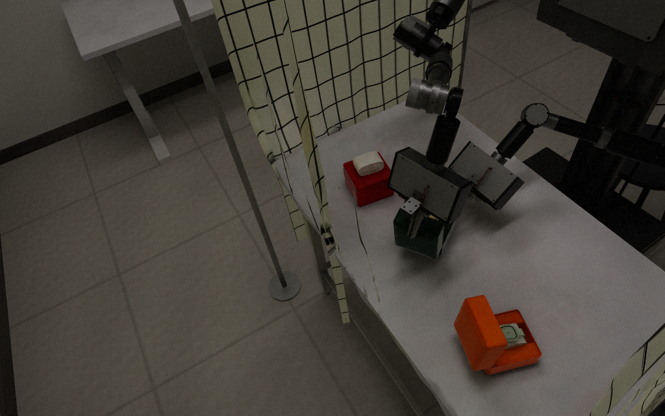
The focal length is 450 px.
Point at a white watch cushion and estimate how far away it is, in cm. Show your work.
Pixel: (365, 161)
Opposite edges: (355, 167), (381, 159)
Apparent size = √((381 − 355)² + (167 − 159)²) = 27 px
True size ≈ 6.9 cm
Depth = focal length × true size ÷ apparent size = 450 × 6.9 ÷ 27 = 115.0 cm
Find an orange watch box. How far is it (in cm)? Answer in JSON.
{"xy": [487, 353], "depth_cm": 80.0}
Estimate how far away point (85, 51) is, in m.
1.929
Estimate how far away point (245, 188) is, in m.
1.441
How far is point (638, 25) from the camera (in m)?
0.858
